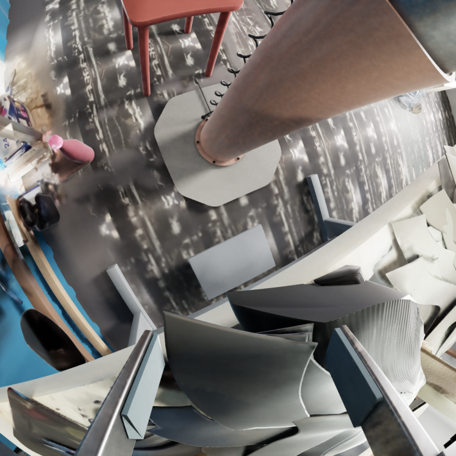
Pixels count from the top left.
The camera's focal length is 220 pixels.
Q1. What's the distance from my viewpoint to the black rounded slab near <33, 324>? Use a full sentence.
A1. The camera sees the black rounded slab near <33, 324> at a depth of 6.4 inches.

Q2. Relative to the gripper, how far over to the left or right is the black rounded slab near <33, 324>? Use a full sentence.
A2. Relative to the jaws, the side-to-side position of the black rounded slab near <33, 324> is 8.8 inches left.

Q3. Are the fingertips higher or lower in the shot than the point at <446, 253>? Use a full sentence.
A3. In the shot, the fingertips appear lower than the point at <446, 253>.

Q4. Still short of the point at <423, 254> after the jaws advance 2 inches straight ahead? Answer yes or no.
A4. Yes.

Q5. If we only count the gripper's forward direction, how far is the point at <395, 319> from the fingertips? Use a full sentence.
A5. Measured along the approach axis, the fingertips are short of the point at <395, 319> by 0.4 inches.

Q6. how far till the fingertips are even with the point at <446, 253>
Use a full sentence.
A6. The fingertips would come level with the point at <446, 253> after a forward move of 3.9 inches.

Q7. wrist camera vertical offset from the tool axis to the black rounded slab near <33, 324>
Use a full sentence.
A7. In the end effector frame, the vertical misalignment between the approach axis and the black rounded slab near <33, 324> is 2.6 inches down.

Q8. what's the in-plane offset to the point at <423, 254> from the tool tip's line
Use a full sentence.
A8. To line the gripper up with the point at <423, 254>, it should move 8.3 inches right and 0.1 inches up.

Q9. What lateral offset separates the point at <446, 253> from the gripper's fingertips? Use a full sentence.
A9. The lateral shift required before the jaws line up with the point at <446, 253> is 10.7 inches right.

